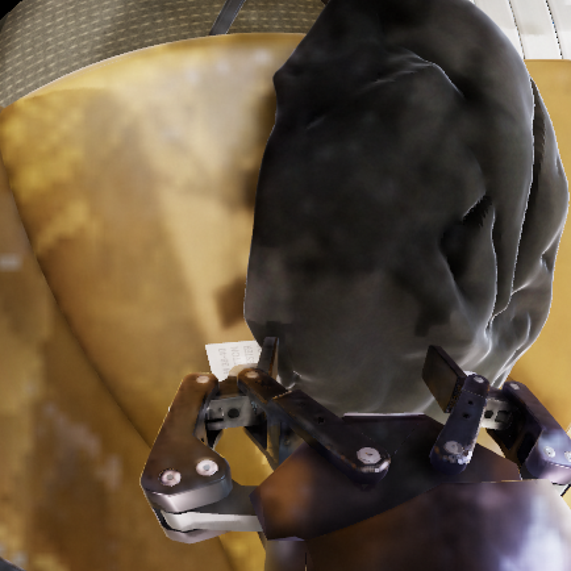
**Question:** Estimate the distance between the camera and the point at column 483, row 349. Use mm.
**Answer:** Somewhere near 182 mm.

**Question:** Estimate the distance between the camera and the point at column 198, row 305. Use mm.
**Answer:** Somewhere near 223 mm.

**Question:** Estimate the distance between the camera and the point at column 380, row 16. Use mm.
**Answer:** Somewhere near 138 mm.

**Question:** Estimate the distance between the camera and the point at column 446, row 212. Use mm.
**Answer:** Somewhere near 154 mm.

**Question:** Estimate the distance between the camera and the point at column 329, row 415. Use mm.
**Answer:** Somewhere near 79 mm.

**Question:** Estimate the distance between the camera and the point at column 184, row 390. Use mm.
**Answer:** Somewhere near 95 mm.

